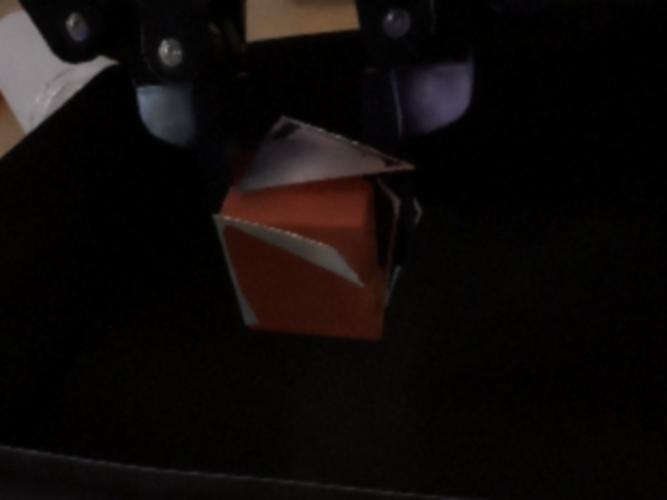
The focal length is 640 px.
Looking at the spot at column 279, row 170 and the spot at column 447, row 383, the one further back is the spot at column 447, row 383.
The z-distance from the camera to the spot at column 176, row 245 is twenty-one centimetres.
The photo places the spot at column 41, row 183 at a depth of sixteen centimetres.
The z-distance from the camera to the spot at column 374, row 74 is eleven centimetres.
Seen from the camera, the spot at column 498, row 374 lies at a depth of fifteen centimetres.
